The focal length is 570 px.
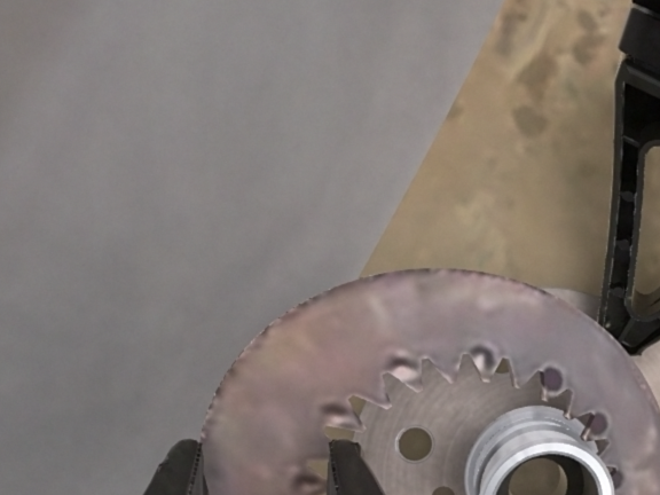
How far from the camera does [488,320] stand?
0.107 m

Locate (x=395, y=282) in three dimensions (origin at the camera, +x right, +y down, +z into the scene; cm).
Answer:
(1.2, 0.6, 10.4)

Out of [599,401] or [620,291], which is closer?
[599,401]

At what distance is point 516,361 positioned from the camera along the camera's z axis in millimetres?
108

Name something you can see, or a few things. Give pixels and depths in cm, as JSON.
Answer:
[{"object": "rusty toothed disc", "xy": [465, 308], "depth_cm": 10.6}]

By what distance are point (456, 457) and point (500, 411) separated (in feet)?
0.058

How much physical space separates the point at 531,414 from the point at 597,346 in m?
0.043

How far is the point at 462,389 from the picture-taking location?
156 mm

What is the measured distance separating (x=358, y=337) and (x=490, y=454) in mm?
58

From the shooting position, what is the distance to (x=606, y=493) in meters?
0.104

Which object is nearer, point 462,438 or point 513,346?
point 513,346

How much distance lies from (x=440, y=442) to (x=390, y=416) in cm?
1.7

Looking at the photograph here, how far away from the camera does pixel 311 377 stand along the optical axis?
0.100 m

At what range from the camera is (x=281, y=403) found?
0.323 ft

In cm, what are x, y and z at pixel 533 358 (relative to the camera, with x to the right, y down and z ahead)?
(4.1, 2.2, 10.8)

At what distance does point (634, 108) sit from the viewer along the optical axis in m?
0.116

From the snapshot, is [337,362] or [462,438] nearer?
[337,362]

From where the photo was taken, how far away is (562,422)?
0.142m
